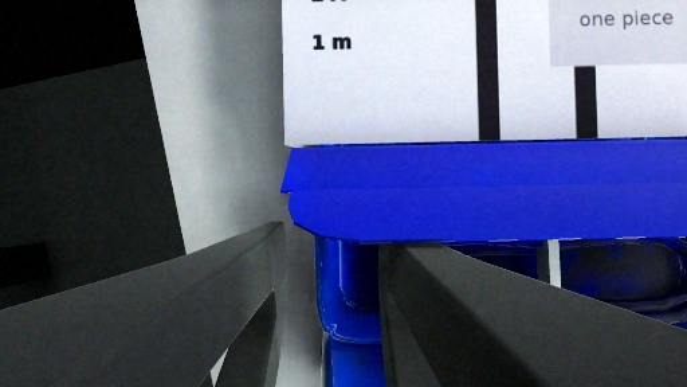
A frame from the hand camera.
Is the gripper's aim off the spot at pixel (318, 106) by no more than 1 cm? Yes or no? no
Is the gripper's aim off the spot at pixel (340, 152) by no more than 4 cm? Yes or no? yes
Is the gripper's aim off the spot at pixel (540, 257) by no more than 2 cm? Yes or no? no
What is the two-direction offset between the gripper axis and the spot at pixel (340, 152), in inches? Right 0.1 in / up 0.7 in.
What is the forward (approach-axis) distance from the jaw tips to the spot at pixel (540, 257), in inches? Approximately 0.2 in.
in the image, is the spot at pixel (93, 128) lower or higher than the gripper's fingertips Higher.
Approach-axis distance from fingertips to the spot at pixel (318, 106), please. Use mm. Approx. 12 mm.
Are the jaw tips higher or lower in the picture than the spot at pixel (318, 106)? Lower.
